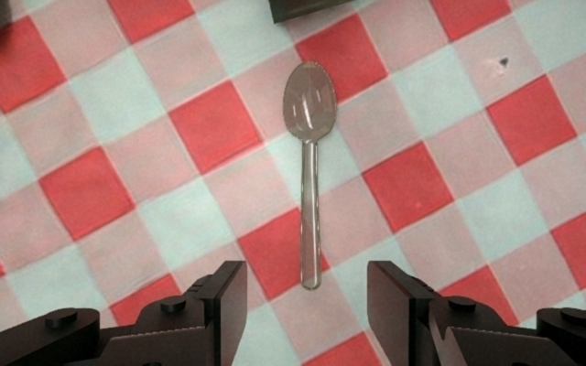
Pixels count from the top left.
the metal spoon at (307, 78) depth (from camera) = 17 centimetres
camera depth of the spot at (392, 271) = 9 centimetres
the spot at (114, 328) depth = 7 centimetres
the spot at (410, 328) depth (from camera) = 7 centimetres
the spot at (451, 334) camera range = 4 centimetres
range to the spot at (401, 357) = 8 centimetres
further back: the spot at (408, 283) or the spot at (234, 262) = the spot at (234, 262)
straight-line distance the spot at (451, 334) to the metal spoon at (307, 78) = 15 centimetres
